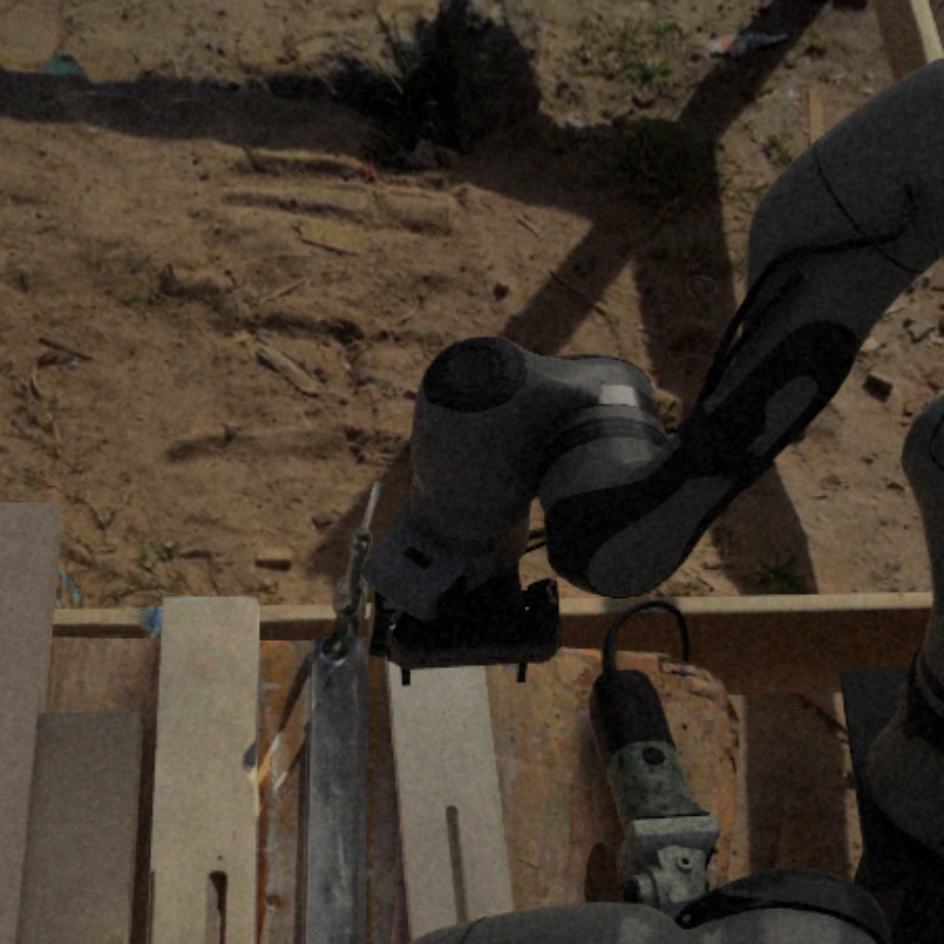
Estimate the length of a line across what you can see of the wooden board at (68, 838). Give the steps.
True span ~ 8.9 cm
Opposite edges: (27, 836), (135, 843)
Span in the image = sqrt((135 - 27)**2 + (843 - 836)**2) = 108 px
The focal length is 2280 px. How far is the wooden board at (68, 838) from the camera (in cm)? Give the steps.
Depth = focal length * true span / span in the image = 2280 * 8.9 / 108 = 187.9 cm
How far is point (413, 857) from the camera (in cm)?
185.0
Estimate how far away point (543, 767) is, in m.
1.966
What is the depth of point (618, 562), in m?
1.530
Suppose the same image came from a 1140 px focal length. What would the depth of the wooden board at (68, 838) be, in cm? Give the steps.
Depth = focal length * true span / span in the image = 1140 * 8.9 / 108 = 93.9 cm
